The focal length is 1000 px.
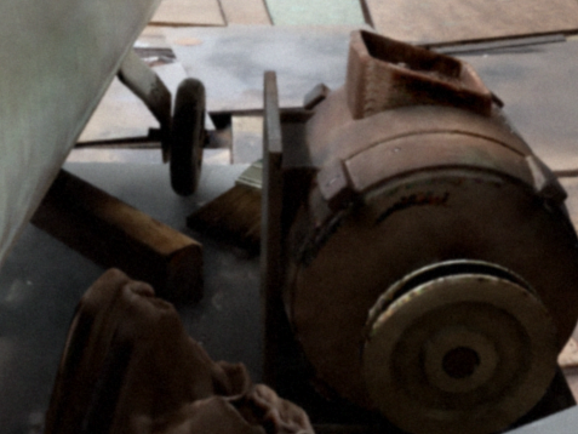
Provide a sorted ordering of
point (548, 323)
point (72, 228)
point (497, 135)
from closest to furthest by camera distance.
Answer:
point (548, 323), point (497, 135), point (72, 228)

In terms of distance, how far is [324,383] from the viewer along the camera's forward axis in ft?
1.968

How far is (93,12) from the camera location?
0.576 meters

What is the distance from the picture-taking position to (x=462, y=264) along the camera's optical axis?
51.3 cm

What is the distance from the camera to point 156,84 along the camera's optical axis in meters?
0.885

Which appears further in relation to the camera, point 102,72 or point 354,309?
point 102,72

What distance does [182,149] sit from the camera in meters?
0.840

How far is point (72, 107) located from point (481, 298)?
23.8 centimetres

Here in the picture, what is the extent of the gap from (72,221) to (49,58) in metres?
0.332

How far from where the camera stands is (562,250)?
56.1cm

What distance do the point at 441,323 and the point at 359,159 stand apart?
4.28 inches

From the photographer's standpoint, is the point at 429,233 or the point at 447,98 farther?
the point at 447,98

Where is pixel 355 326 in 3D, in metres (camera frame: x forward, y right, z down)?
(0.574, 0.038, 0.063)

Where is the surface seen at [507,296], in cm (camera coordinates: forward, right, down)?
(50.6, 11.0, 4.0)

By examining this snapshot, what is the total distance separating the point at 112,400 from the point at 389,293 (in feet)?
0.494

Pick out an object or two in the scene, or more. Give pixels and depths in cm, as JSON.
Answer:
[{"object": "rusty electric motor", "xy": [367, 284], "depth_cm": 56.2}]

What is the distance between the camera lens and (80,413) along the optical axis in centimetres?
50.0

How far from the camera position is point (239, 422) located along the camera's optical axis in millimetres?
451
